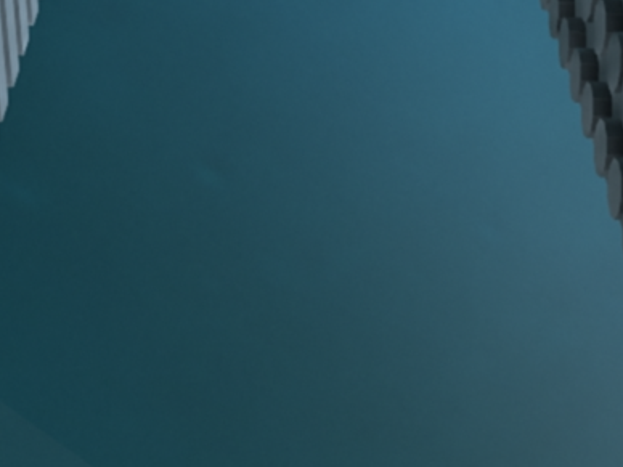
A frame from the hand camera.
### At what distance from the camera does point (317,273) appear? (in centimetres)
roughly 20.1 cm

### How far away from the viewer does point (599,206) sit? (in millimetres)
roughly 203 mm

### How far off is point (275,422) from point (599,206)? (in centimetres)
roughly 5.6 cm

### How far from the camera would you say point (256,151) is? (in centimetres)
roughly 18.8 cm

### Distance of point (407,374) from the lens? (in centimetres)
roughly 21.5 cm

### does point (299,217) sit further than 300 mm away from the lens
nope

